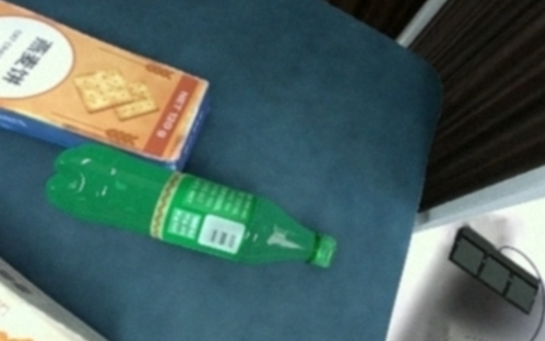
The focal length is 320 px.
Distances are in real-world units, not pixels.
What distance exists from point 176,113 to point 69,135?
88mm

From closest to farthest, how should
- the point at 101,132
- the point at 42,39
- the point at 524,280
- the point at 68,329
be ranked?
the point at 68,329
the point at 101,132
the point at 42,39
the point at 524,280

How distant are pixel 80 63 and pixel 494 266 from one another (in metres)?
1.43

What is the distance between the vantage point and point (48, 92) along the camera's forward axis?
0.30 metres

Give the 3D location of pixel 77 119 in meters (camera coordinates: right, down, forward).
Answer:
(-0.158, -0.041, 0.296)

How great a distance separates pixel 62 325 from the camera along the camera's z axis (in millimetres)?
236

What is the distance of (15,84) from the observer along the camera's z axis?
0.30 meters

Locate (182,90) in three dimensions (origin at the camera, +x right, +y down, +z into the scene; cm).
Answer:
(-8.1, -7.4, 32.6)

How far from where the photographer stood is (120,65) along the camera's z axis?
0.32 metres

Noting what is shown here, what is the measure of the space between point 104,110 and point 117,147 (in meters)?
0.04

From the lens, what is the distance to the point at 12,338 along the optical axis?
0.23 meters

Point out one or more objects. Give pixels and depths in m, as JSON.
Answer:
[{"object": "green plastic bottle", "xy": [132, 200], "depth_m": 0.264}, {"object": "black rectangular slab", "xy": [472, 245], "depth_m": 1.179}]

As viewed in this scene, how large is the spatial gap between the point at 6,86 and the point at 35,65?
28mm

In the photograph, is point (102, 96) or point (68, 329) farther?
point (102, 96)

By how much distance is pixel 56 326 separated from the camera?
234mm

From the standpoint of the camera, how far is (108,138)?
29.4 cm

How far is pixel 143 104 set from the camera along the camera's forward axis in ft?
1.03

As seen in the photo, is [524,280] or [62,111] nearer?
[62,111]
